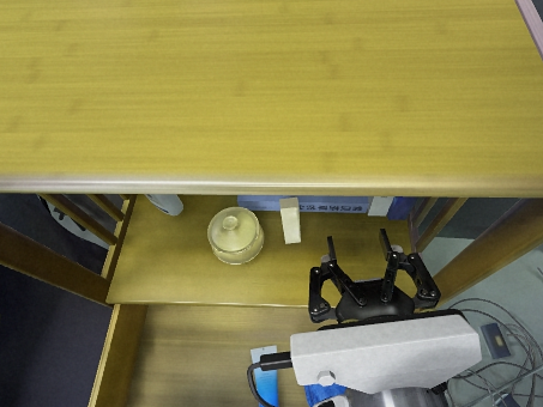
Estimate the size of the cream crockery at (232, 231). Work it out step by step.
Actual span ≈ 7.8 cm
Endpoints: (212, 231), (256, 231)
Span in pixels = 256 − 212 = 44 px
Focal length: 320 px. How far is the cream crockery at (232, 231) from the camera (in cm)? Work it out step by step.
Depth = focal length × actual span / span in pixels = 320 × 7.8 / 44 = 56.7 cm
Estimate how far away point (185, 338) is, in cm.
67.8
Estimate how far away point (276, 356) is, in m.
0.252
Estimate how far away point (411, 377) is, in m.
0.252
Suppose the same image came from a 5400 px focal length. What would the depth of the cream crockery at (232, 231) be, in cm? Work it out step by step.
Depth = focal length × actual span / span in pixels = 5400 × 7.8 / 44 = 957.3 cm
